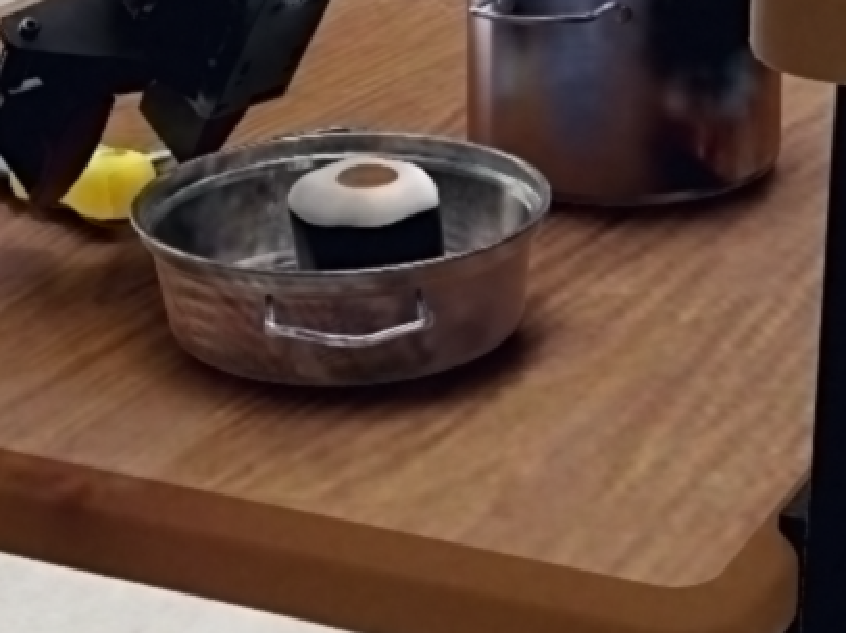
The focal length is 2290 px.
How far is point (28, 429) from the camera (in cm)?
52.1
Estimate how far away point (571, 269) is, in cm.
59.8
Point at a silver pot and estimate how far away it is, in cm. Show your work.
Pixel: (232, 267)
Edge pixels: (154, 255), (531, 255)
Size in pixels = 531 − 154 = 377 px
Actual size ≈ 8.8 cm
Distance from the camera = focal length × actual size ÷ size in pixels = 2290 × 8.8 ÷ 377 = 53.5 cm
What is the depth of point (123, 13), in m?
0.571
